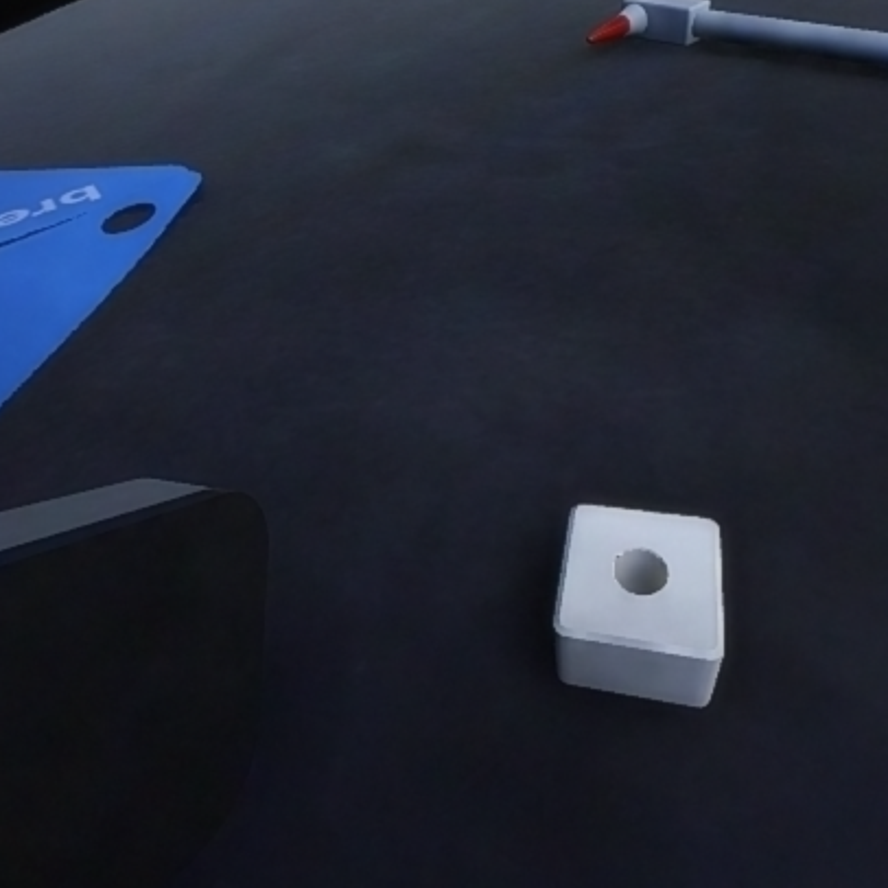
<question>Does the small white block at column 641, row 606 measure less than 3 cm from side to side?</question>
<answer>yep</answer>
